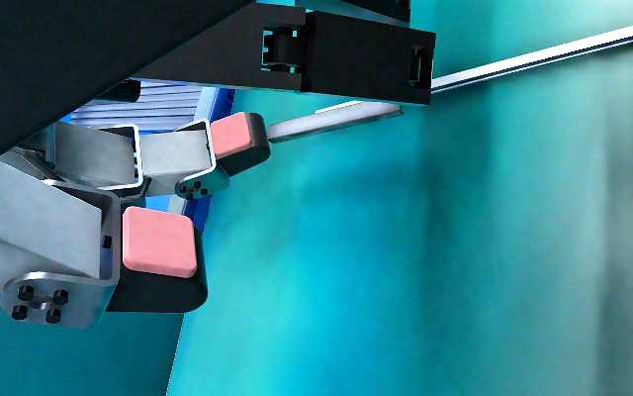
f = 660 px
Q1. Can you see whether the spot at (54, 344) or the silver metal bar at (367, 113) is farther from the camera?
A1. the spot at (54, 344)

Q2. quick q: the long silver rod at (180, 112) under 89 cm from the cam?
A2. yes

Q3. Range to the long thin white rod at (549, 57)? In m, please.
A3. 0.300 m

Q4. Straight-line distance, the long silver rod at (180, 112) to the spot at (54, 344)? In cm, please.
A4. 112.4 cm

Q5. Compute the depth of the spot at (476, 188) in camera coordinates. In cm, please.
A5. 30.3 cm

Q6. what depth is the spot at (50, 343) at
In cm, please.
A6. 160.8 cm

